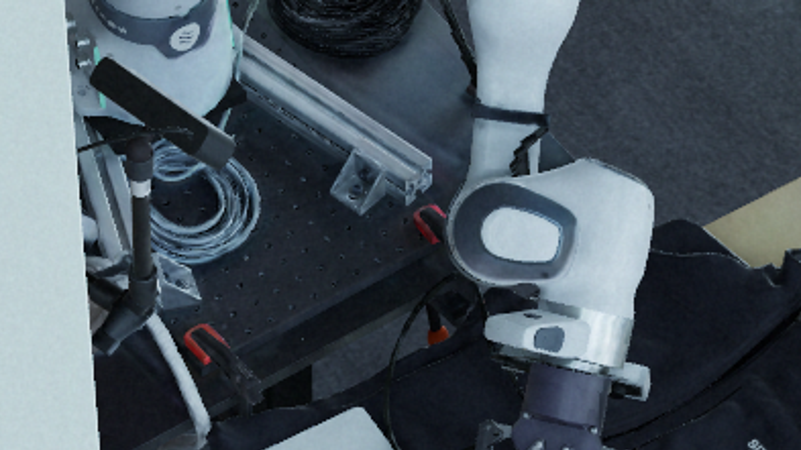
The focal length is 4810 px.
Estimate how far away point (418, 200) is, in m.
4.73
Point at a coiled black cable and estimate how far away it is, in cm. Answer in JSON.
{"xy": [321, 31], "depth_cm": 483.6}
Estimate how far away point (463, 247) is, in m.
4.29
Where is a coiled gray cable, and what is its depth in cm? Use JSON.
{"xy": [215, 178], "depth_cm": 472.6}
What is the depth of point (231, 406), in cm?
460.3
